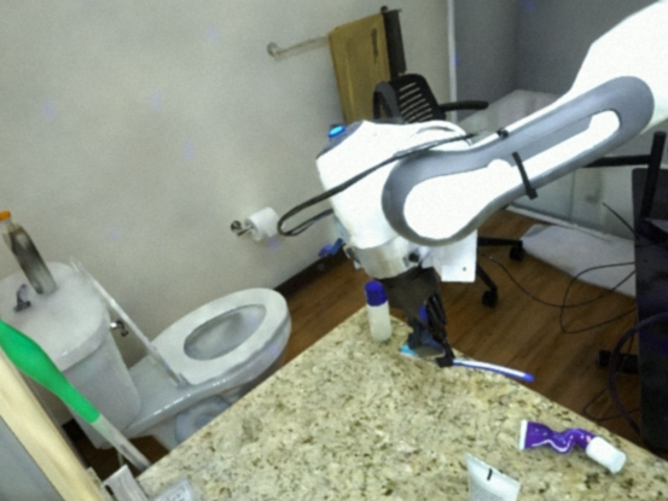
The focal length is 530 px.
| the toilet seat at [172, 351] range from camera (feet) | 5.5 |
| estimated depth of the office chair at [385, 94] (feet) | 6.6 |
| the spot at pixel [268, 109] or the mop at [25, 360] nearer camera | mop at [25, 360] |
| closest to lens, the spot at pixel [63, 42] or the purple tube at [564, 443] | purple tube at [564, 443] |
